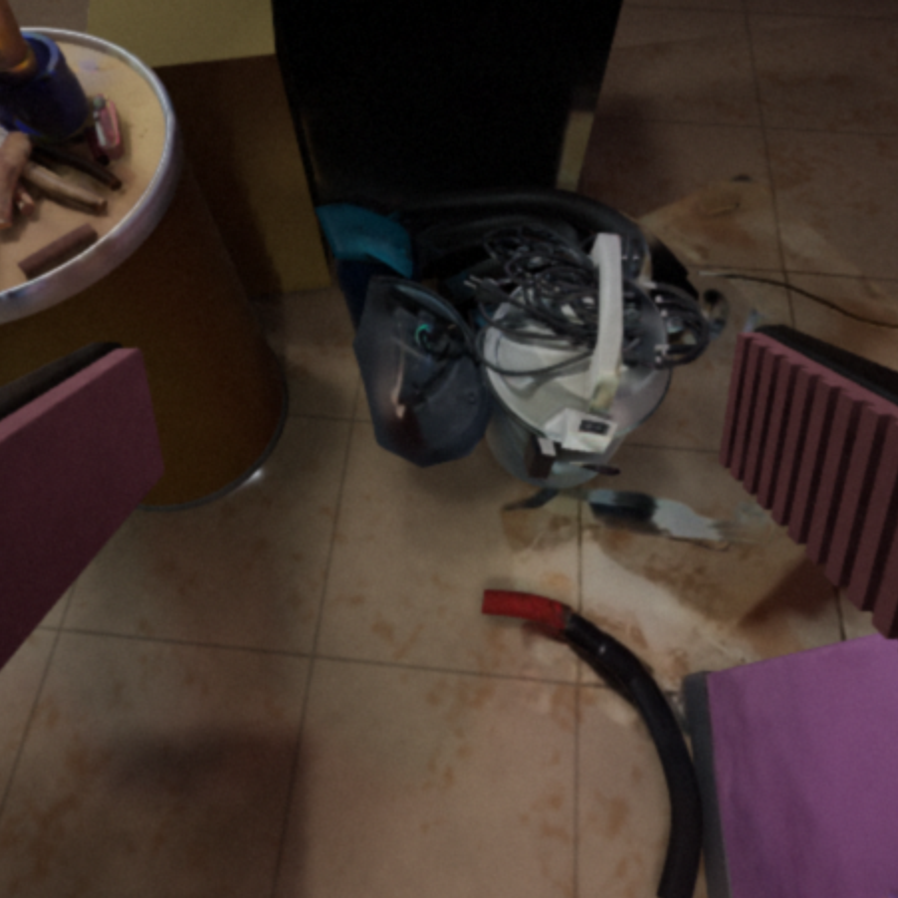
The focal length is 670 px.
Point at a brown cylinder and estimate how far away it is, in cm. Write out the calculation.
Location: (40, 261)
Endpoints: (22, 269), (93, 228)
Apparent size = √((93 − 22)² + (269 − 228)²) = 82 px
Real size ≈ 7.3 cm
Depth = focal length × real size ÷ apparent size = 670 × 7.3 ÷ 82 = 59.6 cm
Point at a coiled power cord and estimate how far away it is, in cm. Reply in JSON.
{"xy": [484, 293], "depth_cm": 85.7}
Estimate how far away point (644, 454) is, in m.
1.163
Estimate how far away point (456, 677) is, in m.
1.012
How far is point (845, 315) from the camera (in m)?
1.281
